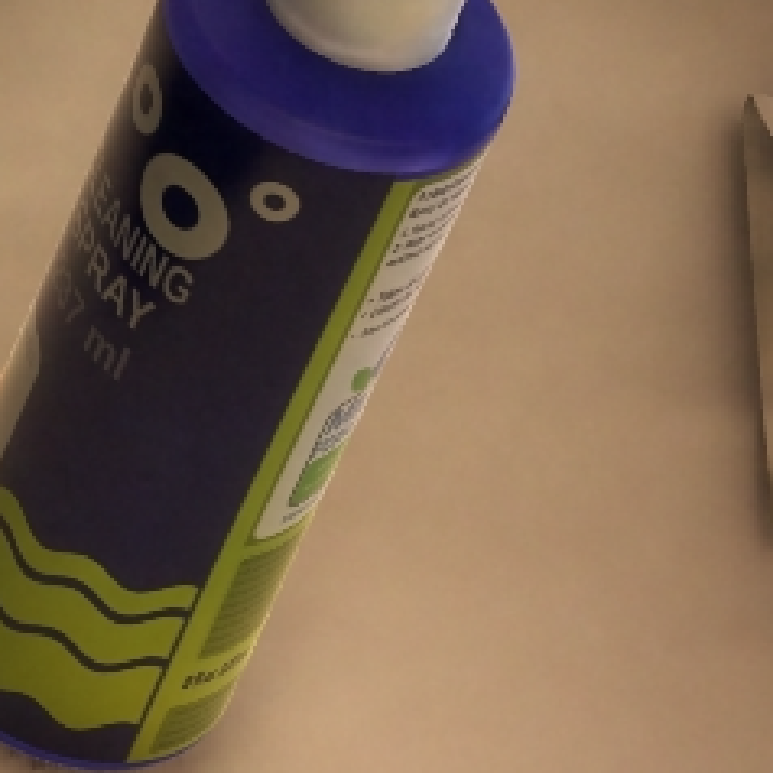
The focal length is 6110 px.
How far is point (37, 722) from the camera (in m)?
0.917
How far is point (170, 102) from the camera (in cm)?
84.6
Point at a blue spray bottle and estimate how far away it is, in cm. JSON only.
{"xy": [118, 625], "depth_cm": 90.1}
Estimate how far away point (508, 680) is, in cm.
96.4
